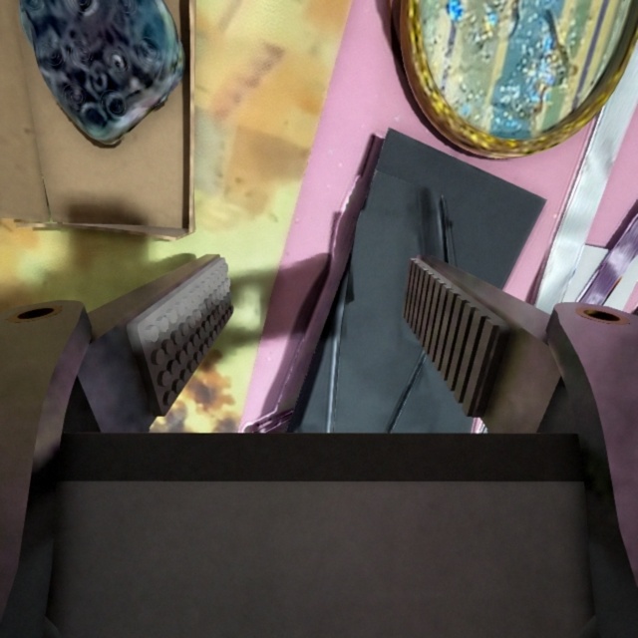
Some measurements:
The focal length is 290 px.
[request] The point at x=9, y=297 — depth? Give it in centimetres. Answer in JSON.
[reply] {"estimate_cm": 14.6}
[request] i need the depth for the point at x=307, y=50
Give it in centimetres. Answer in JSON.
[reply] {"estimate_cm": 12.9}
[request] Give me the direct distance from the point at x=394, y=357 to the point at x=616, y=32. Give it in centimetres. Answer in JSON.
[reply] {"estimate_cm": 18.7}
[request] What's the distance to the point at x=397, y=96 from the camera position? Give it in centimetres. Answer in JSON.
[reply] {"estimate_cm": 14.0}
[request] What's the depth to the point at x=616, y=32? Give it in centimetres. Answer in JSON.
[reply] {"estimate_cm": 13.7}
